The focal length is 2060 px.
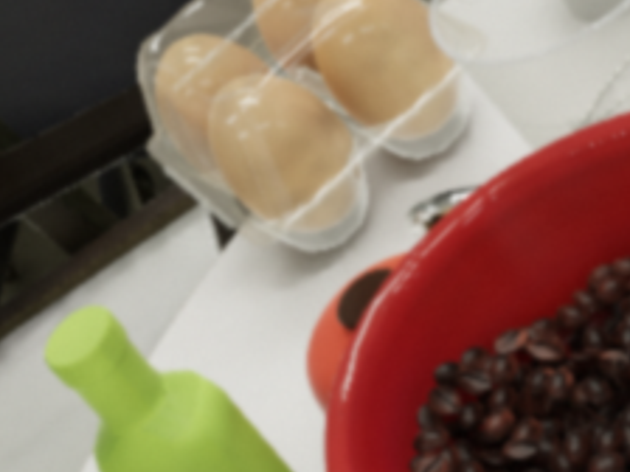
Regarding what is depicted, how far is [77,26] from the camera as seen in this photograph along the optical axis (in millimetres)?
1579

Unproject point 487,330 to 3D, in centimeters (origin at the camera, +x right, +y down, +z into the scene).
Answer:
(5.0, 2.7, 59.3)

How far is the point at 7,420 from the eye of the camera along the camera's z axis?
1.369 m

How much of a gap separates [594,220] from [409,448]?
0.086 meters

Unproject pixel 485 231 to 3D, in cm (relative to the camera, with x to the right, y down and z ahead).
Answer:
(4.9, -0.1, 59.1)

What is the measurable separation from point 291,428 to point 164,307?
66.2 centimetres

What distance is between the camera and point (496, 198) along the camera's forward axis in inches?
23.23

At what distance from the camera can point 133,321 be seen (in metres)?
1.328

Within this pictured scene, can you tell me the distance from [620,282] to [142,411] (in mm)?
143

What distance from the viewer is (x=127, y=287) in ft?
4.404

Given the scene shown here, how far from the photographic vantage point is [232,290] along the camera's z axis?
0.729 m

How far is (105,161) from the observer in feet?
4.161

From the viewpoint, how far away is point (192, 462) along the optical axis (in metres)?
0.544
